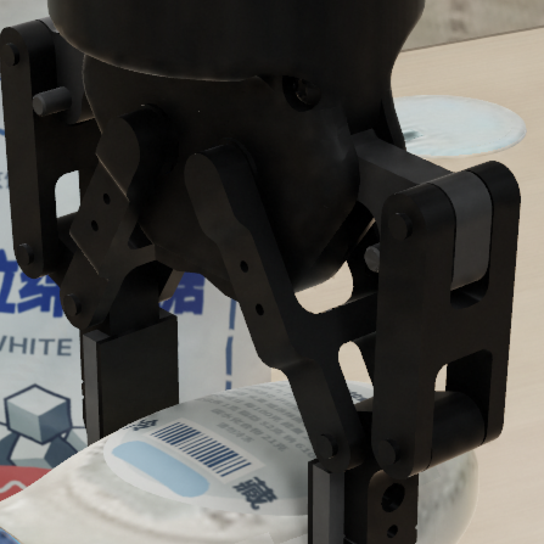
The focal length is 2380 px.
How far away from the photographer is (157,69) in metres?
0.448

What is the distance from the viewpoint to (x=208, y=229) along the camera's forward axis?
472 millimetres

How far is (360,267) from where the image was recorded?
0.489 metres

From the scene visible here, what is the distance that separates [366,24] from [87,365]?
126 millimetres

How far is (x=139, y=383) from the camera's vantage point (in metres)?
0.543

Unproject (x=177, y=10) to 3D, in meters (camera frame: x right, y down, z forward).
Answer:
(-0.017, -0.048, 0.440)

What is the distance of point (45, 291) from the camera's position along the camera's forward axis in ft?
2.170

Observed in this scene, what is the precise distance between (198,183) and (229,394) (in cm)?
8.3

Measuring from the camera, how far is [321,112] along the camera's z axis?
0.452 metres

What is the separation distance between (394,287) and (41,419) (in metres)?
0.235

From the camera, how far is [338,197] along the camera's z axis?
1.494 ft

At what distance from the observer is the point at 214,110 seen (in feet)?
1.555

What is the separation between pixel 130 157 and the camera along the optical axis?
0.486 meters

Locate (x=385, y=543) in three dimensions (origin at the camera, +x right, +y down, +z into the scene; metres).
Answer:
(0.023, 0.055, 0.485)

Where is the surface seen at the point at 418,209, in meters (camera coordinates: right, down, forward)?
(0.026, -0.011, 0.433)
